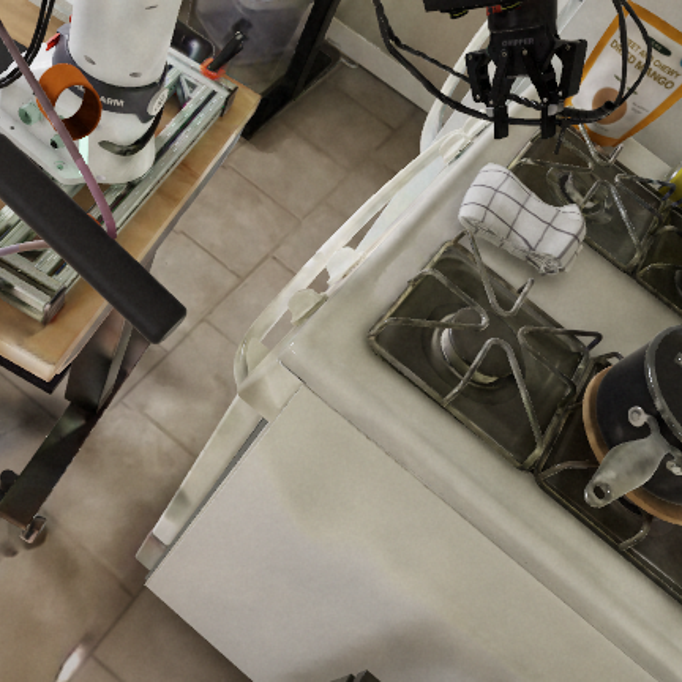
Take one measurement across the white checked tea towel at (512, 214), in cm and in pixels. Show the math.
Real size ≈ 15.4 cm
Endpoints: (467, 190), (579, 250)
Size in pixels = sqrt((579 - 467)^2 + (250 - 190)^2) = 127 px
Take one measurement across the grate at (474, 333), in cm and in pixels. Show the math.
Real size ≈ 22.0 cm
Endpoints: (408, 280), (565, 406)
Size in pixels = sqrt((565 - 408)^2 + (406 - 280)^2) = 201 px
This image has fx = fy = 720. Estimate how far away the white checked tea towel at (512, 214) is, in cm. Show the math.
Depth = focal length * real size / size in pixels = 720 * 15.4 / 127 = 87.3 cm
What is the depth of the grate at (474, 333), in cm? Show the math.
Depth = focal length * real size / size in pixels = 720 * 22.0 / 201 = 78.8 cm
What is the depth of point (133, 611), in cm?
140.4
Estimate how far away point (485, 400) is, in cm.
78.8
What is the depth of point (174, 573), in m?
1.28
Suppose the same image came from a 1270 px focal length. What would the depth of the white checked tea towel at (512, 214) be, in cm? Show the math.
Depth = focal length * real size / size in pixels = 1270 * 15.4 / 127 = 154.0 cm
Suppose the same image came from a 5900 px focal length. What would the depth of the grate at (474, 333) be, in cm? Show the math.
Depth = focal length * real size / size in pixels = 5900 * 22.0 / 201 = 645.8 cm
